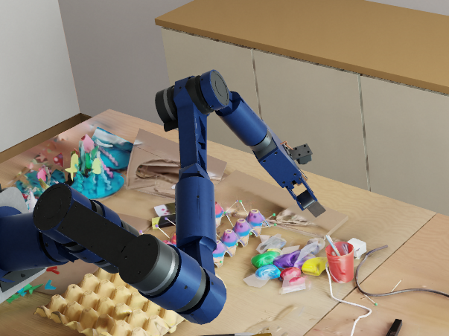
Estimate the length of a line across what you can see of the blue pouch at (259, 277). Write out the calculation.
True size ≈ 7.3 cm
Edges: (247, 284), (276, 268)
Apparent size = √((276 − 247)² + (284 − 268)²) = 33 px
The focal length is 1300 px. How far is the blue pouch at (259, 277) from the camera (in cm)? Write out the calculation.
Distance from the camera = focal length × true size / apparent size = 1300 × 7.3 / 33 = 287.6 cm
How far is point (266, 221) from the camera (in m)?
3.014
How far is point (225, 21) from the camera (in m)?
3.951
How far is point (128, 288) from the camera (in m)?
2.829
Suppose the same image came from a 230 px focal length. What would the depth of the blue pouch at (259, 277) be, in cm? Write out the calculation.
Distance from the camera = focal length × true size / apparent size = 230 × 7.3 / 33 = 50.9 cm
